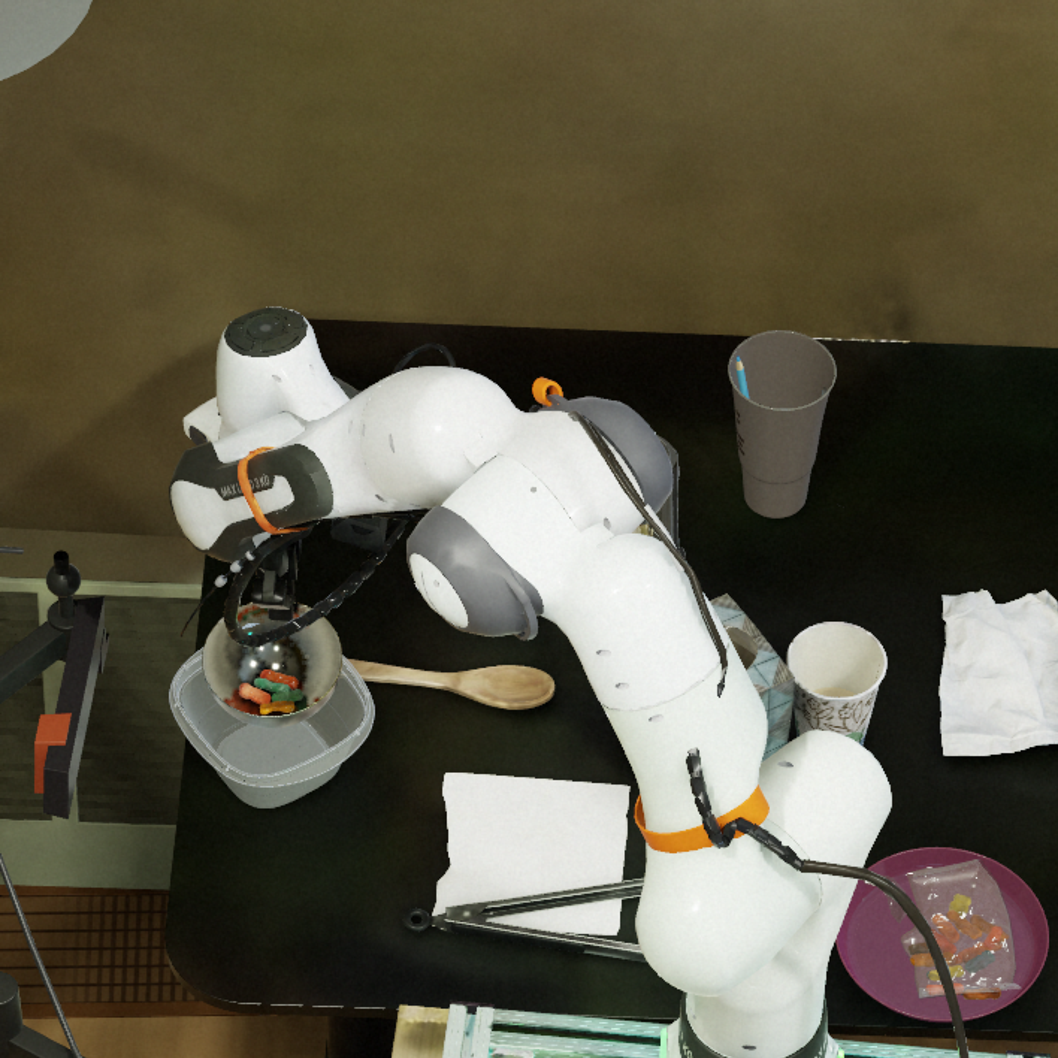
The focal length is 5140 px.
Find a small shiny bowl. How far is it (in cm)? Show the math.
Pixel: (241, 664)
Opposite edges: (203, 672), (340, 672)
Size in pixels = 340 - 203 = 137 px
Actual size ≈ 11.9 cm
Depth = focal length × actual size / size in pixels = 5140 × 11.9 / 137 = 446.5 cm
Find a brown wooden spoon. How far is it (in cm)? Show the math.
Pixel: (474, 686)
Opposite edges: (379, 682), (554, 688)
Size in pixels = √((554 - 379)² + (688 - 682)²) = 175 px
Actual size ≈ 15.9 cm
Depth = focal length × actual size / size in pixels = 5140 × 15.9 / 175 = 467.0 cm
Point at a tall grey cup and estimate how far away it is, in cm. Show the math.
Pixel: (785, 404)
Opposite edges: (735, 413), (820, 434)
Size in pixels = √((820 - 735)² + (434 - 413)²) = 88 px
Actual size ≈ 8.1 cm
Depth = focal length × actual size / size in pixels = 5140 × 8.1 / 88 = 473.1 cm
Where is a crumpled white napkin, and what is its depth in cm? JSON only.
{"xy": [1034, 677], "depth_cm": 467.6}
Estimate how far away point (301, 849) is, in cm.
453.6
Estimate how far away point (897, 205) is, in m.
4.793
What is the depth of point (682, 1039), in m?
4.150
